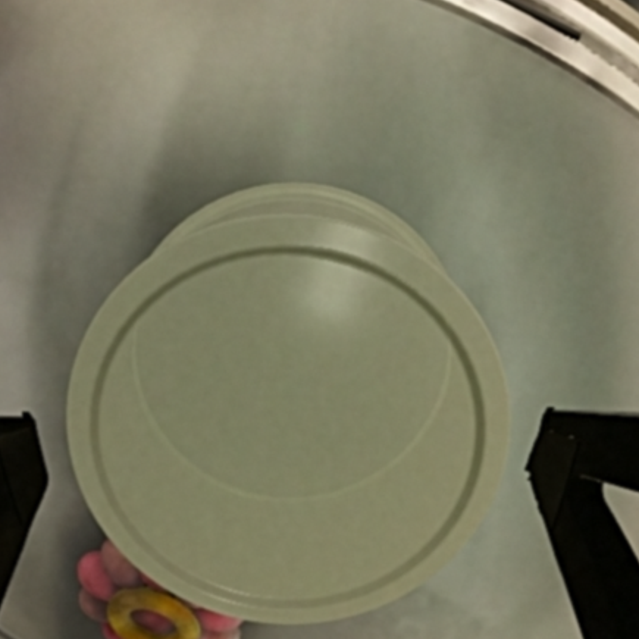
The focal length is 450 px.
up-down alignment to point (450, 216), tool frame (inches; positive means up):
1.7
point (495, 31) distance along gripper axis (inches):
2.8
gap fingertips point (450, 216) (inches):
3.7
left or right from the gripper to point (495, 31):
right
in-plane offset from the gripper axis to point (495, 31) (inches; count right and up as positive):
[2.6, 4.3]
